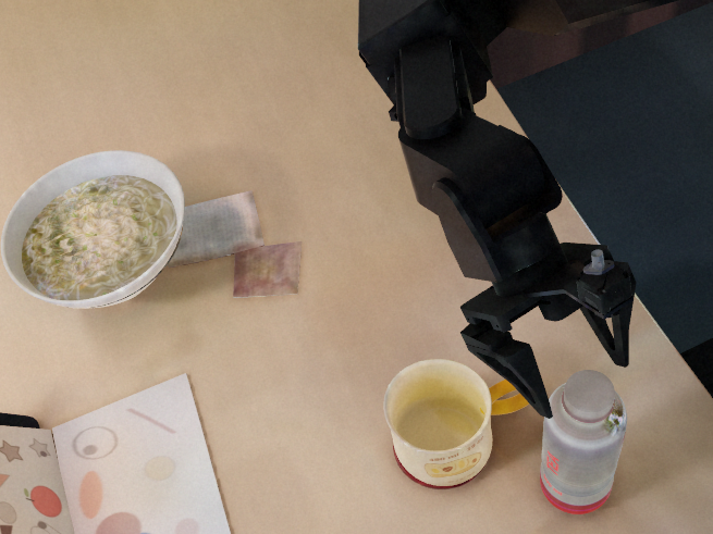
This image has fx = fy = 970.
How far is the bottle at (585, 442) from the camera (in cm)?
76.4
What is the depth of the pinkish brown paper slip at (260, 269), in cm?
111.9
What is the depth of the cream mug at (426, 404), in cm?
91.4
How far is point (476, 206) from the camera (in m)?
0.67
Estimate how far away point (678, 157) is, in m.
1.99
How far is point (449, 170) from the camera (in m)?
0.68
